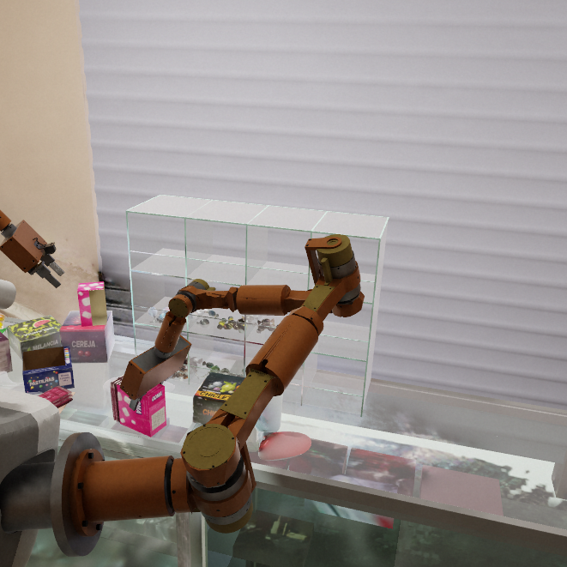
### Of the two, point (x=97, y=470) and the empty blue cardboard box at (x=48, y=365), which one is farther back?
The empty blue cardboard box at (x=48, y=365).

### what's the real distance the empty blue cardboard box at (x=48, y=365) to point (x=117, y=492)
Round it.
About 87 cm.

### i need the depth for point (x=314, y=226)
Round it.
About 129 cm.

### closer to camera: point (x=151, y=489) or point (x=153, y=394)?
Point (x=151, y=489).

### Can you estimate how far point (x=334, y=308) is from point (x=59, y=471)? Round it.
About 52 cm.

### What's the distance from my viewpoint to point (x=117, y=492)? Round it.
About 77 cm.

### Let me know the depth of point (x=59, y=471). Round it.
About 75 cm.

### Would you say point (x=334, y=308) lies more than 150 cm from where the camera is? True or false?
False.

